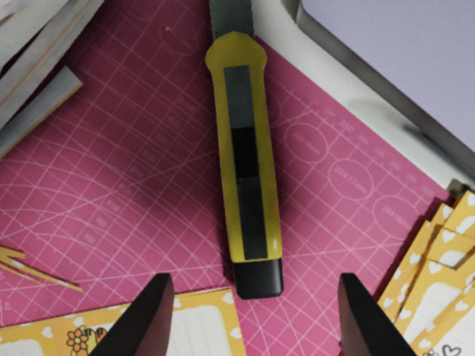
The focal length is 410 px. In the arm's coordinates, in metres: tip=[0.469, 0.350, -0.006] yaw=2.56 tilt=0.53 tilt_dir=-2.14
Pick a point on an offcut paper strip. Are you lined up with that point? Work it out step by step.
Offcut paper strip: at (19, 92)
Where the gripper would land: (260, 236)
Gap right in the image ≈ -0.107 m
Gap up in the image ≈ 0.064 m
Image right, in the arm's axes = (cos(yaw), sin(yaw)) = (cos(2.56), sin(2.56)) = (-0.836, 0.549)
Image up, in the arm's axes = (-sin(yaw), cos(yaw)) = (-0.549, -0.836)
Move = gap right × image right + gap up × image up = -0.107 × (-0.836, 0.549) + 0.064 × (-0.549, -0.836) = (0.054, -0.112) m
Goal = tip + move = (0.469, 0.350) + (0.054, -0.112) = (0.523, 0.238) m
Distance to move = √(0.054² + (-0.112)²) = 0.124 m
Lined up (within 0.02 m)? 0.124 ≥ 0.02, so no
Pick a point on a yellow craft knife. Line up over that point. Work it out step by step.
Yellow craft knife: at (249, 191)
Where the gripper would land: (260, 236)
Gap right in the image ≈ -0.005 m
Gap up in the image ≈ 0.021 m
Image right, in the arm's axes = (cos(yaw), sin(yaw)) = (cos(2.56), sin(2.56)) = (-0.836, 0.549)
Image up, in the arm's axes = (-sin(yaw), cos(yaw)) = (-0.549, -0.836)
Move = gap right × image right + gap up × image up = -0.005 × (-0.836, 0.549) + 0.021 × (-0.549, -0.836) = (-0.007, -0.020) m
Goal = tip + move = (0.469, 0.350) + (-0.007, -0.020) = (0.462, 0.330) m
Distance to move = √((-0.007)² + (-0.020)²) = 0.021 m
Lined up already (within 0.02 m)? 0.021 ≥ 0.02, so no
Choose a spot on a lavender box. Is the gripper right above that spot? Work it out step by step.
Lavender box: at (387, 95)
Where the gripper would land: (260, 236)
Gap right in the image ≈ 0.056 m
Gap up in the image ≈ 0.063 m
Image right, in the arm's axes = (cos(yaw), sin(yaw)) = (cos(2.56), sin(2.56)) = (-0.836, 0.549)
Image up, in the arm's axes = (-sin(yaw), cos(yaw)) = (-0.549, -0.836)
Move = gap right × image right + gap up × image up = 0.056 × (-0.836, 0.549) + 0.063 × (-0.549, -0.836) = (-0.081, -0.022) m
Goal = tip + move = (0.469, 0.350) + (-0.081, -0.022) = (0.388, 0.328) m
Distance to move = √((-0.081)² + (-0.022)²) = 0.084 m
Lined up (within 0.02 m)? 0.084 ≥ 0.02, so no
